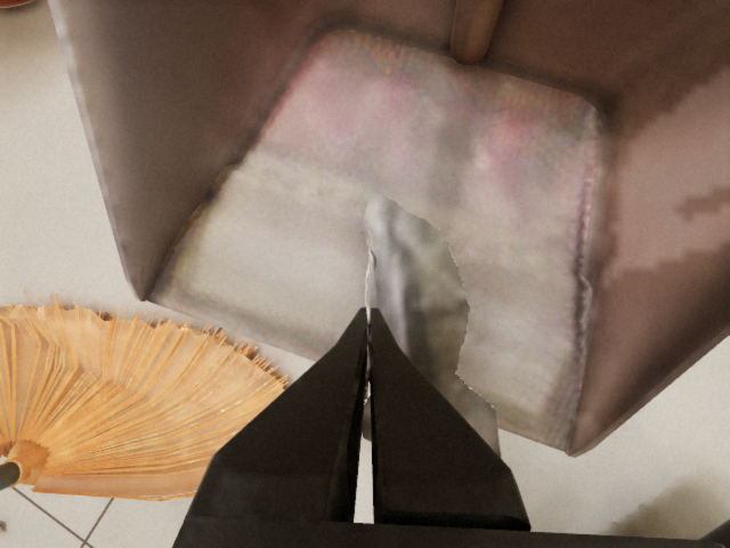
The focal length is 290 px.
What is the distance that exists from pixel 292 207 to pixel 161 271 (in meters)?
0.086

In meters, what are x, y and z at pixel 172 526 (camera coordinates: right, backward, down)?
(-0.206, -0.310, 0.270)

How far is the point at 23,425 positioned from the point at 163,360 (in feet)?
0.378

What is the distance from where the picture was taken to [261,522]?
1.45 inches

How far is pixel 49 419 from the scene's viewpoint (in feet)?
0.855

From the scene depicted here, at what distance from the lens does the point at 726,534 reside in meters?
0.216

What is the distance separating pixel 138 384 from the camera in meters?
0.296

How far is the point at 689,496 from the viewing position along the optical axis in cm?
28.3

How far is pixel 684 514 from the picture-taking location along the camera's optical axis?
283 millimetres

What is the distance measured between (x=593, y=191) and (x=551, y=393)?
0.373 ft

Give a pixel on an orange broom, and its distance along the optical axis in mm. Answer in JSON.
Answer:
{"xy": [71, 396], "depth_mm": 285}

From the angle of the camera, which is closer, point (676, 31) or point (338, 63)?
point (676, 31)

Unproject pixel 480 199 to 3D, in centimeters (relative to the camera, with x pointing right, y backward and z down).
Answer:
(6.6, -16.4, -4.2)

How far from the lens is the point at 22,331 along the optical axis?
1.038ft

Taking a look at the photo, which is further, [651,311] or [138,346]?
[138,346]

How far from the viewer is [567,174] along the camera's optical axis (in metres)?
0.162

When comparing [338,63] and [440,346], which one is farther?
[338,63]
